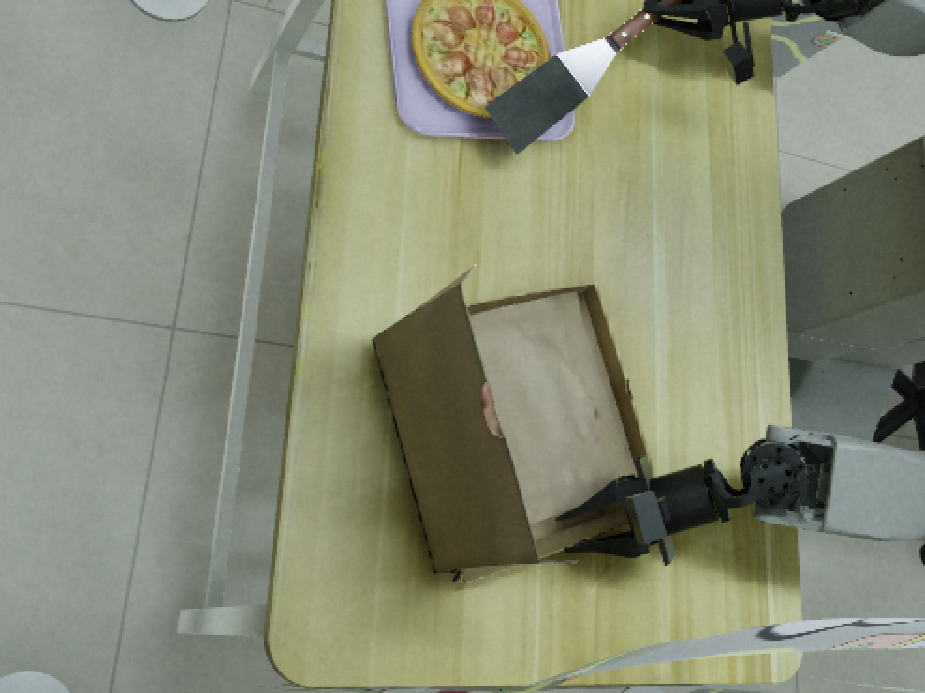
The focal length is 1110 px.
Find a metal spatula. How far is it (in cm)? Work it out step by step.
Position in the image: (525, 124)
Edges: (564, 52), (593, 90)
Span in pixels = sqrt((593 - 564)**2 + (90 - 52)**2) = 48 px
Real span ~ 5.5 cm
Depth = focal length * real span / span in pixels = 1110 * 5.5 / 48 = 127.2 cm
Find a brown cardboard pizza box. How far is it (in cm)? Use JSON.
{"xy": [469, 467], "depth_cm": 92.4}
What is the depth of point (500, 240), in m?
1.216
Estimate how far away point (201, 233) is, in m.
1.807
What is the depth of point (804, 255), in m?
1.448
